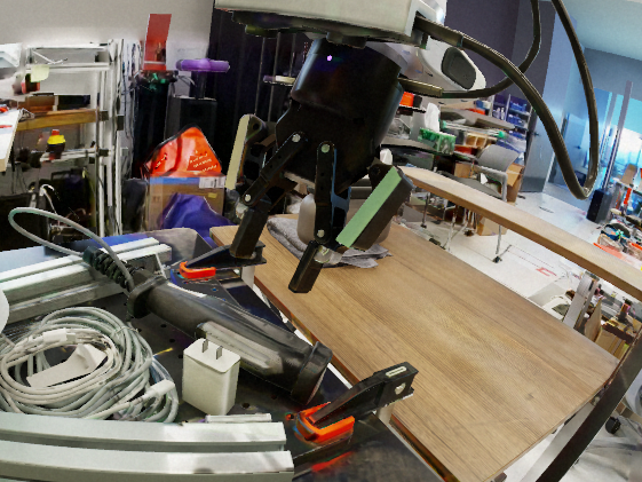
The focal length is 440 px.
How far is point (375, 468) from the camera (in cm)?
29.6
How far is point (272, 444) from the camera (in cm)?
25.0
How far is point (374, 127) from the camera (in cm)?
26.8
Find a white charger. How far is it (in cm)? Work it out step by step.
Location: (208, 396)
Opposite edges: (183, 373), (237, 381)
Apparent size = sqrt((237 - 183)^2 + (381 - 373)^2) = 55 px
Real size: about 4.0 cm
Depth = focal length * real size / apparent size = 440 * 4.0 / 55 = 32.0 cm
